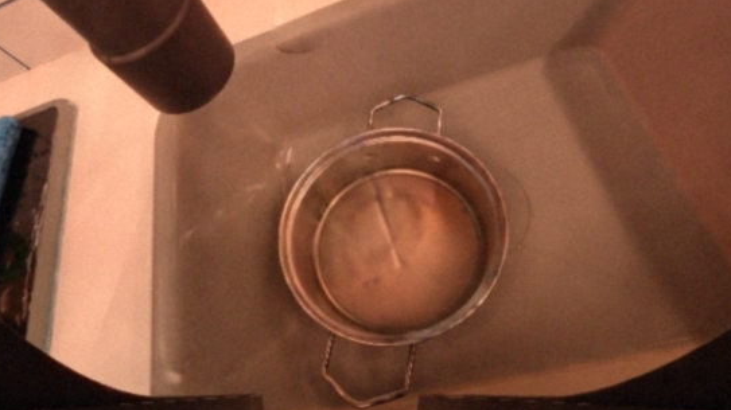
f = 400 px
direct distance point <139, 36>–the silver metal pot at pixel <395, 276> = 156 millimeters.
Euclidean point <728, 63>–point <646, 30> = 41 millimeters.
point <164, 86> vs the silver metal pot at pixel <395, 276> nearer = Point <164, 86>.
